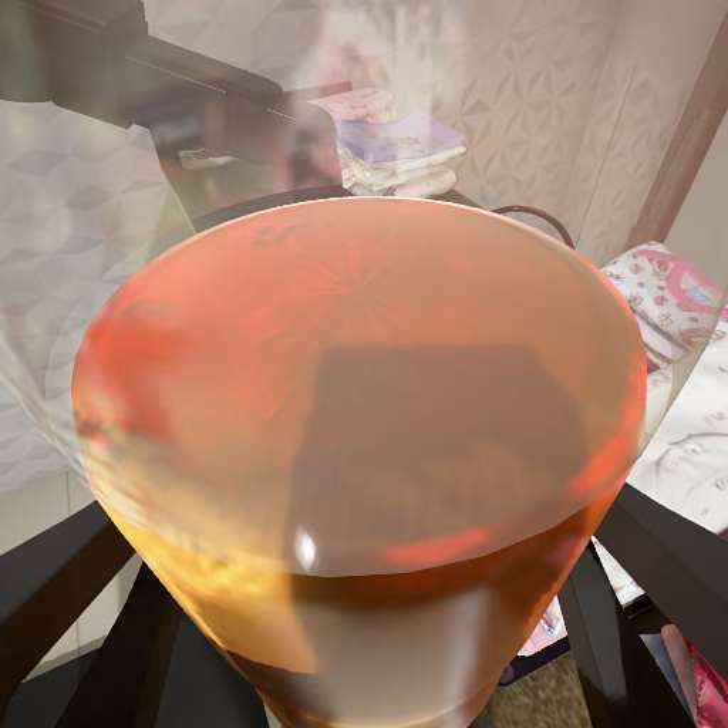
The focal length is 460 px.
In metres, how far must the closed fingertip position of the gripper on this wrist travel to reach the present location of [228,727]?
1.067

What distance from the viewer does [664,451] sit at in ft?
0.938

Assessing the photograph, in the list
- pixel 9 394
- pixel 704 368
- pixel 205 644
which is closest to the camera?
pixel 704 368

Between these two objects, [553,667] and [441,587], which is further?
[553,667]

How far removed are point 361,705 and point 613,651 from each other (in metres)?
0.049

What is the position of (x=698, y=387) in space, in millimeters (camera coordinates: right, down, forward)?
(231, 16, 316)

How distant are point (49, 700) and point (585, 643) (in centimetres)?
124.6

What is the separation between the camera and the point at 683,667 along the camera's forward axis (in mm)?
298

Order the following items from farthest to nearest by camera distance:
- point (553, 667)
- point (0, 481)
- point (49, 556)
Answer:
point (0, 481) → point (553, 667) → point (49, 556)

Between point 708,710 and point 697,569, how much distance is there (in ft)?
0.968

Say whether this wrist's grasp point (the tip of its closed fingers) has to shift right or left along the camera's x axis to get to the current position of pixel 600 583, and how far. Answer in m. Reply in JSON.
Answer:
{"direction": "right", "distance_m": 0.045}

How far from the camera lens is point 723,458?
0.920 ft

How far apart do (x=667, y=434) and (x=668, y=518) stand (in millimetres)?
272

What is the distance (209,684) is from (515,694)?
0.829m

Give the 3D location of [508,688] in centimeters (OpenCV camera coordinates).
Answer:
(11.2, 25.2, 35.6)

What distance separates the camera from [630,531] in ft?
0.230

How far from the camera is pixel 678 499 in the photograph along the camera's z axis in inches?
10.41

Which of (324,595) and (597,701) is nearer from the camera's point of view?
(324,595)

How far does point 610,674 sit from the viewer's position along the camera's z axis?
0.268ft

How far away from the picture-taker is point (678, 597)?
0.198 ft

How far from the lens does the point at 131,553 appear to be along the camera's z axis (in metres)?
0.078

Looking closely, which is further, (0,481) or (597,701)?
(0,481)

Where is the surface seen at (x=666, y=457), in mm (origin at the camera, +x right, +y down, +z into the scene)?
(186, 57, 283)

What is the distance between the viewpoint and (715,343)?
1.097 ft

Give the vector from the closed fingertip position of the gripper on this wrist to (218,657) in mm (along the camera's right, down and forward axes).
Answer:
(-310, 600, 860)

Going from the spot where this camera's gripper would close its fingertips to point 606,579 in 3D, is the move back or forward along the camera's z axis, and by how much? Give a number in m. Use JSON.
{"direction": "back", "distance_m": 0.020}

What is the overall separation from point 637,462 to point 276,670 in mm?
286
